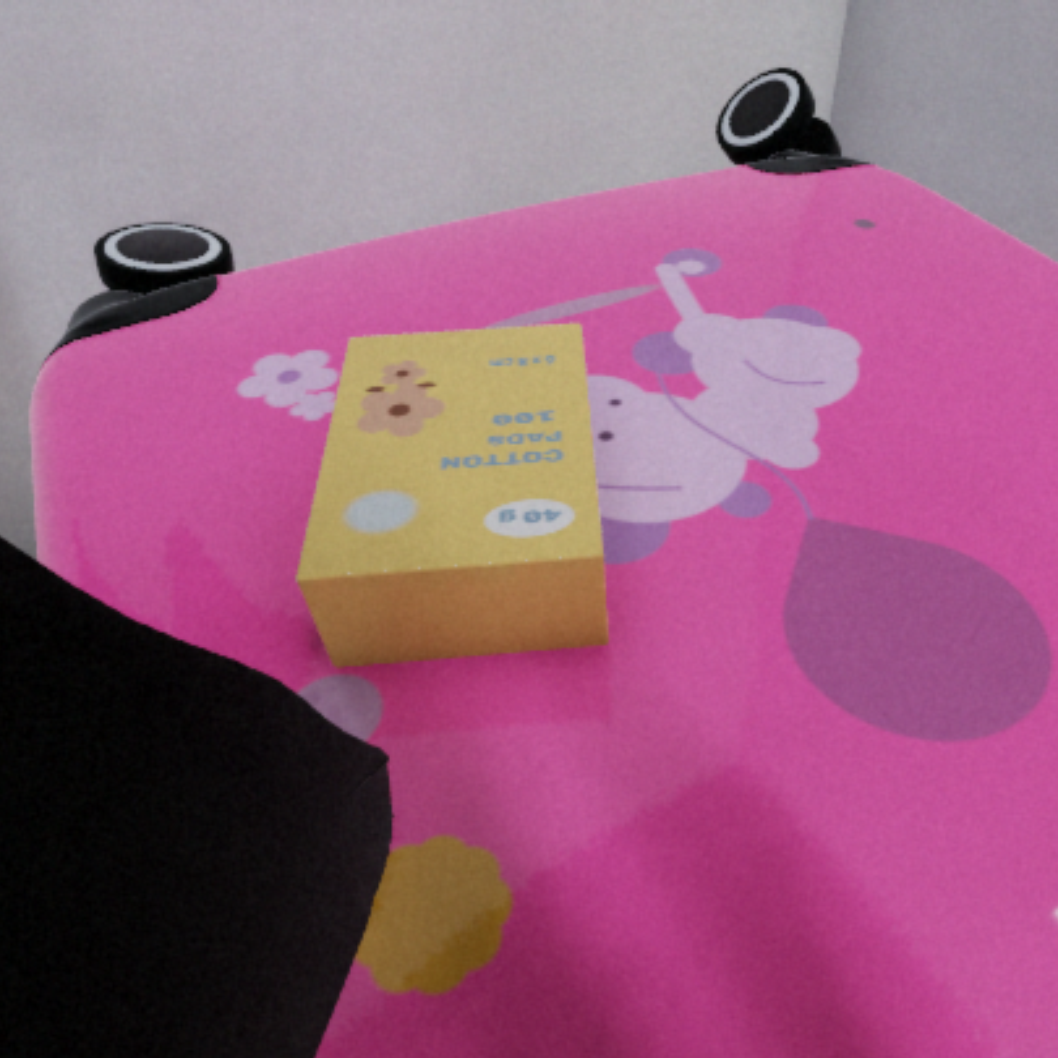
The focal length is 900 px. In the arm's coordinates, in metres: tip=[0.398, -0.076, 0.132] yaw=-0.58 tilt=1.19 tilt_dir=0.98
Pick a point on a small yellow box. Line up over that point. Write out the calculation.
Small yellow box: pixel (463, 421)
Spot straight below the gripper: (729, 1029)
Gap right in the picture ≈ -0.060 m
Gap up in the picture ≈ 0.130 m
Picture right, in the arm's axes = (cos(yaw), sin(yaw)) = (cos(-0.58), sin(-0.58)) = (0.836, -0.548)
Picture up, in the arm's axes = (-sin(yaw), cos(yaw)) = (0.548, 0.836)
Move = gap right × picture right + gap up × picture up = -0.060 × (0.836, -0.548) + 0.130 × (0.548, 0.836) = (0.021, 0.142) m
New position = tip + move = (0.398, -0.076) + (0.021, 0.142) = (0.419, 0.066) m
Length of the move = √(0.021² + 0.142²) = 0.144 m
Lined up before the move (within 0.02 m)? 0.144 ≥ 0.02, so no
